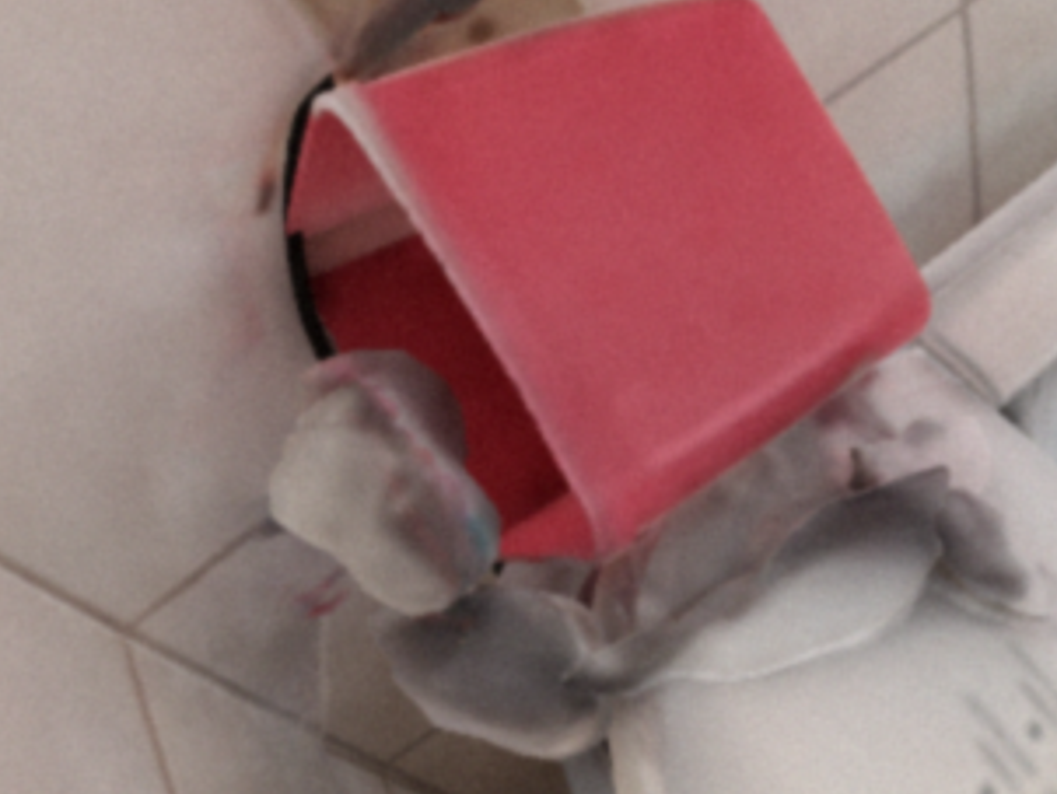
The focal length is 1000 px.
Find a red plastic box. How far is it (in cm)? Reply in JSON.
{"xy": [726, 246], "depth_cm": 20.7}
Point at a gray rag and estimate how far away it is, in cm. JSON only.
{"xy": [400, 519], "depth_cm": 21.6}
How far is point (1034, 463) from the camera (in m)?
0.237
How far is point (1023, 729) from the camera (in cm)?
17.9
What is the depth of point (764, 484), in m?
0.232
